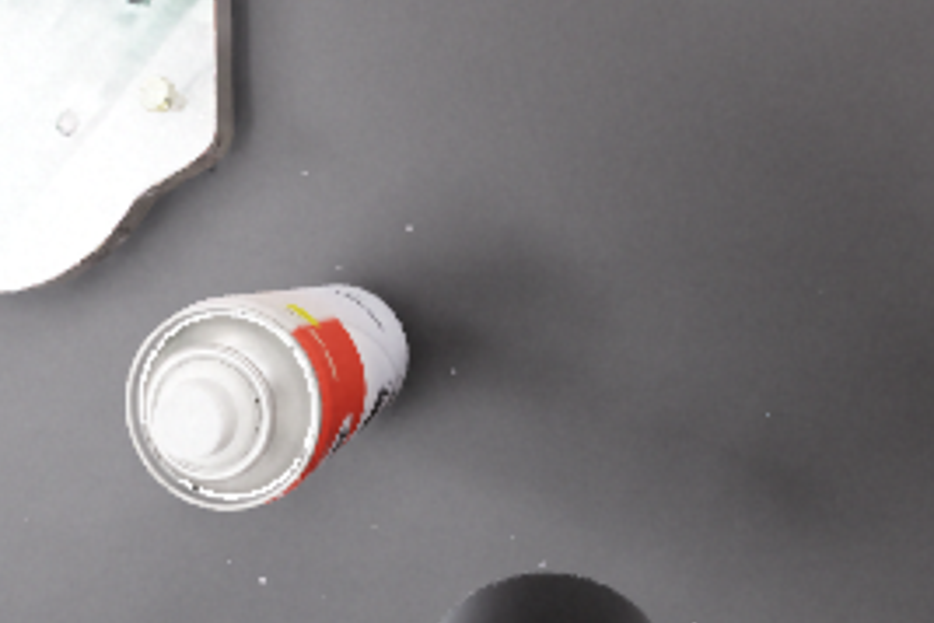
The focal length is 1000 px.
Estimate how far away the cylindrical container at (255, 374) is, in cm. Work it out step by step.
Physical size ~ 4.9 cm
Edge pixels: (194, 305), (328, 456)
Apparent size = sqrt((328 - 194)**2 + (456 - 305)**2) = 202 px
Depth = focal length * physical size / apparent size = 1000 * 4.9 / 202 = 24.3 cm
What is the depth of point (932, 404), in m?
0.37
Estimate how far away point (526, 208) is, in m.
0.36
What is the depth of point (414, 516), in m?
0.38
